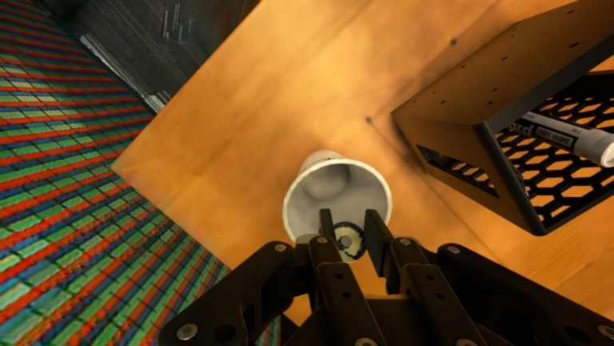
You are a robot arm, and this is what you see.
The black box seen at 559,74 lies at roughly 13 cm from the camera.
The real-world distance between the black box seen at 559,74 and point 329,96 is approximately 17 cm.
In this image, the depth of point 329,96 is roughly 26 cm.
